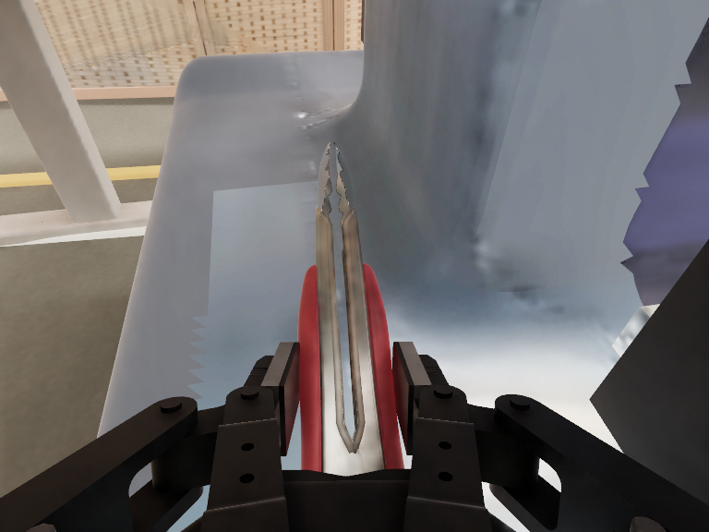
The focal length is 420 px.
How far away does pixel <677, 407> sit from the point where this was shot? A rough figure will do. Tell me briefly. Looking through the camera, pixel <677, 407> is about 13 cm away.
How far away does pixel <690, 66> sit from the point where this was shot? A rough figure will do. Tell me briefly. Looking through the camera, pixel <690, 66> is about 16 cm away.
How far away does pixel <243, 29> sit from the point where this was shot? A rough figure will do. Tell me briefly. Looking through the camera, pixel <243, 29> is about 122 cm away.
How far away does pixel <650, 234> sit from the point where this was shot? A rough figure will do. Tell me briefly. Looking through the camera, pixel <650, 234> is about 22 cm away.
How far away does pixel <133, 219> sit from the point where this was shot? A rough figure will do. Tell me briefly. Looking through the camera, pixel <133, 219> is about 83 cm away.
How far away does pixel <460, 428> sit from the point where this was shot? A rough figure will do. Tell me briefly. Looking through the camera, pixel <460, 428> is about 9 cm away.
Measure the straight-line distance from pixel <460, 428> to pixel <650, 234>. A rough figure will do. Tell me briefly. From pixel <460, 428> to pixel <650, 234> it is 20 cm.
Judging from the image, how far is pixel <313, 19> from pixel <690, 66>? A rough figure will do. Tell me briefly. distance from pixel <313, 19> to pixel <690, 66> is roughly 130 cm
